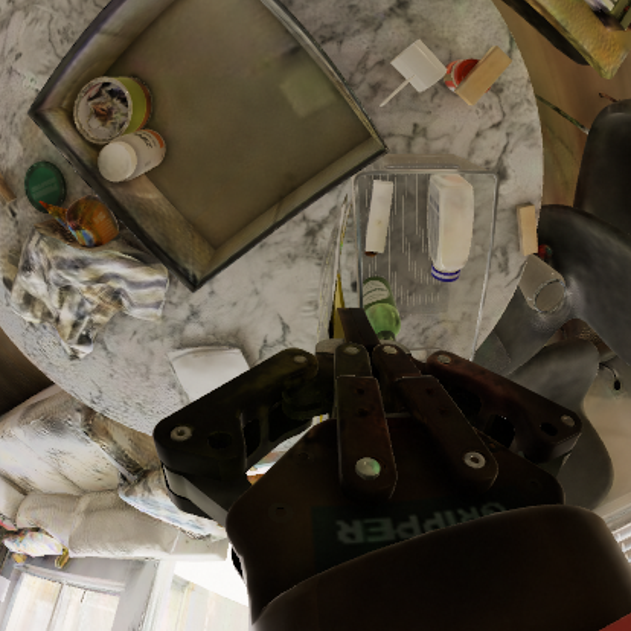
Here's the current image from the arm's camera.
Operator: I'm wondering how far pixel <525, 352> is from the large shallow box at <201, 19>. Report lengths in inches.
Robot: 42.2 in
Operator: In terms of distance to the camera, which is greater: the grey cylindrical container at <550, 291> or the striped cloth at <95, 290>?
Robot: The grey cylindrical container
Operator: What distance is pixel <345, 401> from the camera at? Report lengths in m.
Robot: 0.091 m
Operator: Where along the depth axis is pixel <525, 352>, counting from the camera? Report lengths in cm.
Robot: 96.3 cm
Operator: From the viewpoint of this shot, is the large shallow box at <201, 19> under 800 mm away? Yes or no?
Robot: Yes
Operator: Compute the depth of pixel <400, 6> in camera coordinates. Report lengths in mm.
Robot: 331 mm
